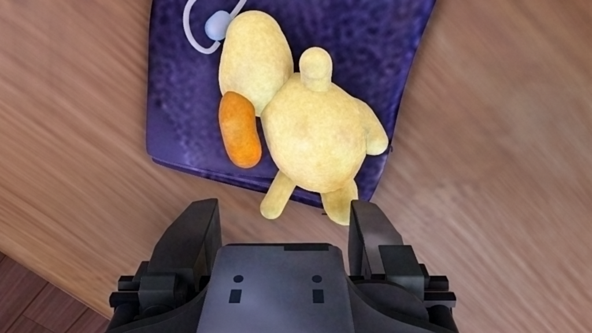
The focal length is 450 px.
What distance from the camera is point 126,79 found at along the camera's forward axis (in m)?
0.20

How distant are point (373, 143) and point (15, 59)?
0.16 m

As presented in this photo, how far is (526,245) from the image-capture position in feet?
0.76

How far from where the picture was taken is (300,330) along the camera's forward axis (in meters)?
0.08

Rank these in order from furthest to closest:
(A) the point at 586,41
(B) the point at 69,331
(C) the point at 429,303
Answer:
(B) the point at 69,331 > (A) the point at 586,41 > (C) the point at 429,303

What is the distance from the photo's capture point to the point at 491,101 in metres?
0.20

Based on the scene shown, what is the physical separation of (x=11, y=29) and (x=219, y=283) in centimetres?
16.5

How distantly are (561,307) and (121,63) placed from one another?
26.3cm

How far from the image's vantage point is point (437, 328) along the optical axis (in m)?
0.11

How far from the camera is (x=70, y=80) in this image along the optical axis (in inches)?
7.76

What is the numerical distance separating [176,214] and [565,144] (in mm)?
190

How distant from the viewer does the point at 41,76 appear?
19.7cm

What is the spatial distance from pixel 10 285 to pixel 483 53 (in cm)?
129.4

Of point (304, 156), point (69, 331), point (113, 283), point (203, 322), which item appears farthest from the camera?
point (69, 331)

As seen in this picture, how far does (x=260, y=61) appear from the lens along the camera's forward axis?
0.512ft

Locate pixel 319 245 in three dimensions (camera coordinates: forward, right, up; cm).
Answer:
(10.0, 0.5, -1.8)

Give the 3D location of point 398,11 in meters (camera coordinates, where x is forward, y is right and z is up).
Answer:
(0.173, 0.040, 0.060)

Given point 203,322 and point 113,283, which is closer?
point 203,322

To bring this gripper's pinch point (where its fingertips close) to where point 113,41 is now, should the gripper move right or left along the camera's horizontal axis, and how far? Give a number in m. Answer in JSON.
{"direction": "left", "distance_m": 0.073}

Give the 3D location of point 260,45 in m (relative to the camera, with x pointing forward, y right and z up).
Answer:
(0.156, -0.012, 0.042)

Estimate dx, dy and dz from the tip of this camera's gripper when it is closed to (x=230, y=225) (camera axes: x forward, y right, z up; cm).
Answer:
(5.6, -3.0, -0.9)

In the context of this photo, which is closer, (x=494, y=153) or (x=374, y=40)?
(x=374, y=40)

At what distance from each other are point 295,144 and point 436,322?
7.4 centimetres

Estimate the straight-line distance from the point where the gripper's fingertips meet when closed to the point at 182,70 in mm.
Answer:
75

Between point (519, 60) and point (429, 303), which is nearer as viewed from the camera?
point (429, 303)

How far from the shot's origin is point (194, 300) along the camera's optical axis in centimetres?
10.7

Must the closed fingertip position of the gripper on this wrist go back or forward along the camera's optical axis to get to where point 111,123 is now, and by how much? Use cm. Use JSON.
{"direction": "forward", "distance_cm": 3.2}
